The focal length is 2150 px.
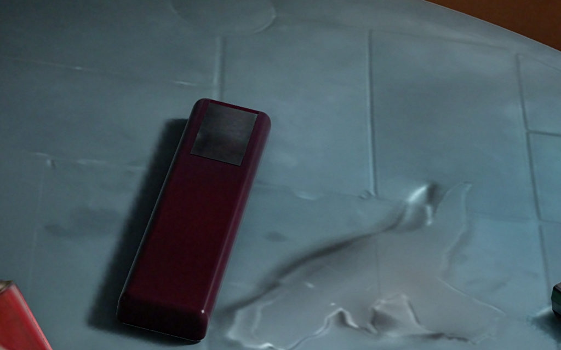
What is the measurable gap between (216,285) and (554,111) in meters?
0.319

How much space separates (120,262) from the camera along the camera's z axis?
1136mm

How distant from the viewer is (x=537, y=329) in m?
1.153

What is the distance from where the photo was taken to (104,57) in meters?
1.294

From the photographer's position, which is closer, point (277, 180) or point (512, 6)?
point (277, 180)

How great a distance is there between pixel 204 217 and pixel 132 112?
0.412ft

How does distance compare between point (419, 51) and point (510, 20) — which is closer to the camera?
point (419, 51)

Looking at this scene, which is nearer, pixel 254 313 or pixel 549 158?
pixel 254 313

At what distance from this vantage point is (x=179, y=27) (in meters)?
1.336

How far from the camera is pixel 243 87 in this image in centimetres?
129.4

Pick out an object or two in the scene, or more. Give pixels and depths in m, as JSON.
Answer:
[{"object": "long dark maroon bar", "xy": [194, 196], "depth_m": 1.164}, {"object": "grey rectangular inset", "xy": [216, 138], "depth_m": 1.211}]

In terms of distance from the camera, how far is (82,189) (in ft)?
3.880

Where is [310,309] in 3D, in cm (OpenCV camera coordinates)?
(1.6, 7.1, 113.2)

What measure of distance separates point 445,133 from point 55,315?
1.010ft

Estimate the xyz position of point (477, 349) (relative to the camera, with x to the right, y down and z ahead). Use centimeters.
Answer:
(10.3, 9.2, 113.0)

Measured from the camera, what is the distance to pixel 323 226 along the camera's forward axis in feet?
3.919

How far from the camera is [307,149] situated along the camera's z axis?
49.34 inches

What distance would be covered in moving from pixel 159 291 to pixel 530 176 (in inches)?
11.06
